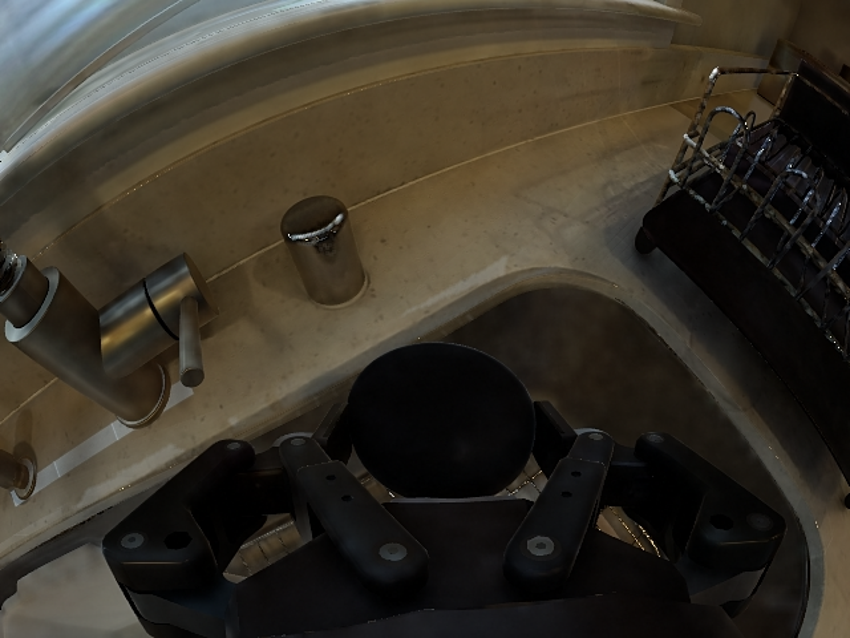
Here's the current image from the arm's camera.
Q1. wrist view, how much up or down to line the jaws with the tap lever?
A. up 5cm B. down 5cm
A1. A

Q2. How far left/right must the TCP travel to sit in line with the tap lever?
A. left 14cm B. right 14cm
A2. A

Q3. Along the approach axis, how far is the tap lever ahead of the jaws? No need to be exact.
A3. 3cm.

